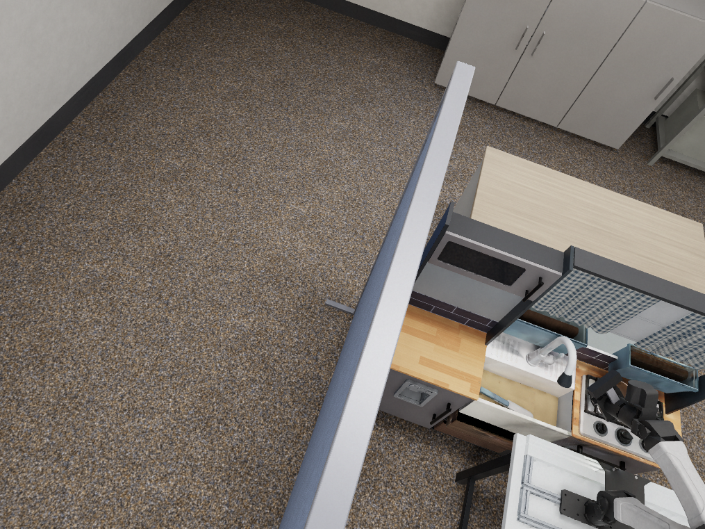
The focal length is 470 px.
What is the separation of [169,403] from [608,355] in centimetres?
162.5

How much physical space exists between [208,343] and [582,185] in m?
1.682

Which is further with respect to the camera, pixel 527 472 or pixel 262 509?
pixel 262 509

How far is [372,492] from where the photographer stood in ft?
5.947

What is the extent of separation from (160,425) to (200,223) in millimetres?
959

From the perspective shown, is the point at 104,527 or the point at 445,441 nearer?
the point at 104,527

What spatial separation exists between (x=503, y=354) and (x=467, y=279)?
36.8cm

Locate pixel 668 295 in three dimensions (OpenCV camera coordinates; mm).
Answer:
(809, 80, 1197)

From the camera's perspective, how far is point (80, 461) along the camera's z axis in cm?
169.7

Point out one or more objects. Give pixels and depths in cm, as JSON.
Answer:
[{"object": "faucet", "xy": [565, 378], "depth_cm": 141.6}, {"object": "dark brown cylinder", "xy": [646, 361], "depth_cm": 153.2}]

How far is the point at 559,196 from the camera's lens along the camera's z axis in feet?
6.019

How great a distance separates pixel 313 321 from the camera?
7.011 feet

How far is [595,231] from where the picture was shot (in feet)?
5.812

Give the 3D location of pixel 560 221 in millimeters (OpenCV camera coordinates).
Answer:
(787, -163, 1766)

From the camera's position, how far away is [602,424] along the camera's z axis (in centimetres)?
152.0

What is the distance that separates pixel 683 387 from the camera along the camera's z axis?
1.501 metres

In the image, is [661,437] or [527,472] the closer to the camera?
[661,437]

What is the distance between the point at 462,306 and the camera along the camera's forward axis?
1.564 m
